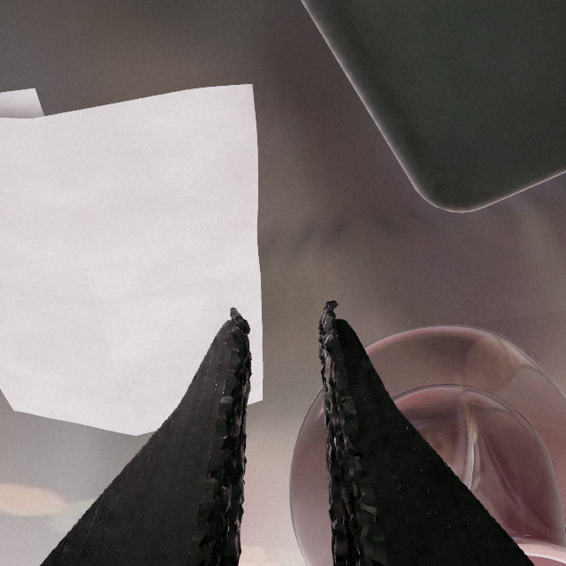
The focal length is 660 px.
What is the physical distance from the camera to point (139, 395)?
174 millimetres

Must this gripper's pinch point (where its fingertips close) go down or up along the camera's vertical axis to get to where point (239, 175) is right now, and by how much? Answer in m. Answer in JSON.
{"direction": "up", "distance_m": 0.032}

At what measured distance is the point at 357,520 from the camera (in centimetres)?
8.6

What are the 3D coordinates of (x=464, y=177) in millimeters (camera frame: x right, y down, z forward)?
(28, -16, 101)

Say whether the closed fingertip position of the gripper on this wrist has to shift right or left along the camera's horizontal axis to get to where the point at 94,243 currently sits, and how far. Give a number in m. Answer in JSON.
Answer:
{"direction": "left", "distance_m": 0.040}

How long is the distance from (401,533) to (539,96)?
0.199 ft

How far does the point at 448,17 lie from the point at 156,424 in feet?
0.457

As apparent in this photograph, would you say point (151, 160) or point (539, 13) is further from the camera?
point (151, 160)

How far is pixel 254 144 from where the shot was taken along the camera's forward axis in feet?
0.410

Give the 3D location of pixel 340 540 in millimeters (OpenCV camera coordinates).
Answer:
(10, 47, 120)

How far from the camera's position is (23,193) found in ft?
0.411

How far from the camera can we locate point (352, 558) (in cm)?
12.2

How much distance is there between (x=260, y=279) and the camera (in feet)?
0.510

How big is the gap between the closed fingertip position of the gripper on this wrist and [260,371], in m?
0.044

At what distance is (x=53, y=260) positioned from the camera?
13.9 cm

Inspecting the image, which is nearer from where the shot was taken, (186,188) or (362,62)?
(362,62)

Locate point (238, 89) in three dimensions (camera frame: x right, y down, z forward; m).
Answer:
(-0.008, -0.034, 0.116)

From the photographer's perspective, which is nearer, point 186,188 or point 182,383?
point 186,188

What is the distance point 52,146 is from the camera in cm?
11.5

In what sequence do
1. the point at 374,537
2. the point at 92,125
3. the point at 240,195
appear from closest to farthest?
the point at 374,537 → the point at 92,125 → the point at 240,195

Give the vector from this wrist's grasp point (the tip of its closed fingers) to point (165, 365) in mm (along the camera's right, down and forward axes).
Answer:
(-31, 10, 26)

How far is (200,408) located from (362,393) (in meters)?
0.027

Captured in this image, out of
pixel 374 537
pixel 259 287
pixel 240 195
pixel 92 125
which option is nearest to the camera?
pixel 374 537

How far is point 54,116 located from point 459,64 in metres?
0.066

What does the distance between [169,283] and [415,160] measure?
0.070 meters

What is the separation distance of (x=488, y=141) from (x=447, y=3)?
0.89 inches

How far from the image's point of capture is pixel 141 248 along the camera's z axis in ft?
0.459
